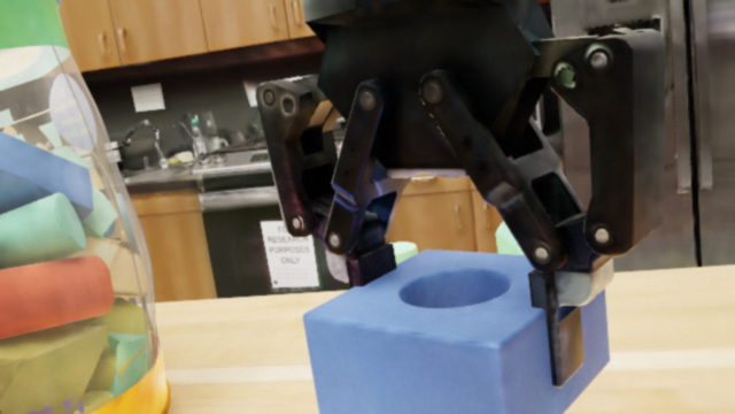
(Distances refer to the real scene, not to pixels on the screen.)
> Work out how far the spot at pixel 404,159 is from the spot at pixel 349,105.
28 mm
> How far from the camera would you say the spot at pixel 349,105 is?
Looks like 244 mm.
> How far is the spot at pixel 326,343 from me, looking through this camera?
About 237 mm from the camera.
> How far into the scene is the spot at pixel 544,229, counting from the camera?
Somewhere near 204 mm.
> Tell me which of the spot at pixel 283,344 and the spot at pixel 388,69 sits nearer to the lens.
It's the spot at pixel 388,69.
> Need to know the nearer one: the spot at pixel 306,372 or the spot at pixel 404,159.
The spot at pixel 404,159, by the look of it.
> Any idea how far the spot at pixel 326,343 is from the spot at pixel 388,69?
approx 91 mm
